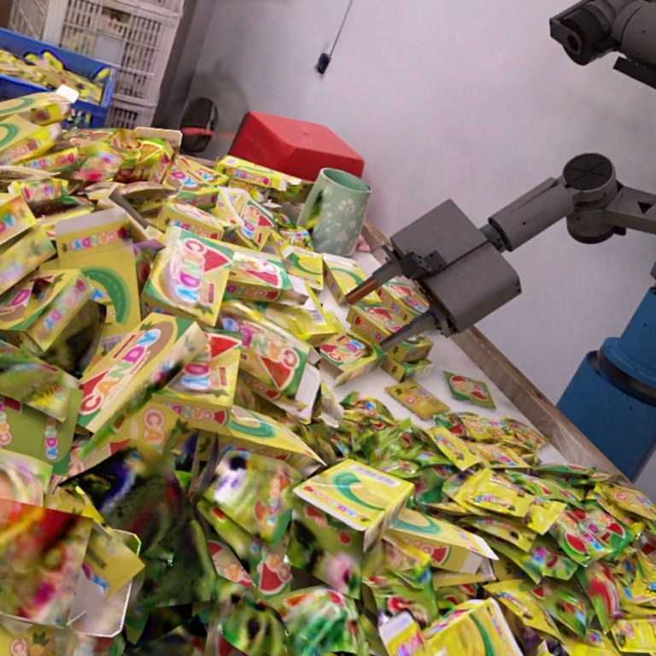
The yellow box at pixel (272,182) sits 126 cm from the camera.
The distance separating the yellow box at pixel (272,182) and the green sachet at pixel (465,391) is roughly 45 cm.
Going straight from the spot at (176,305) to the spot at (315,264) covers 56 cm.
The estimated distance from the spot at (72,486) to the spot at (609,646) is 46 cm.
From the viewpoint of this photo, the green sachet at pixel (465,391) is 101 cm away.
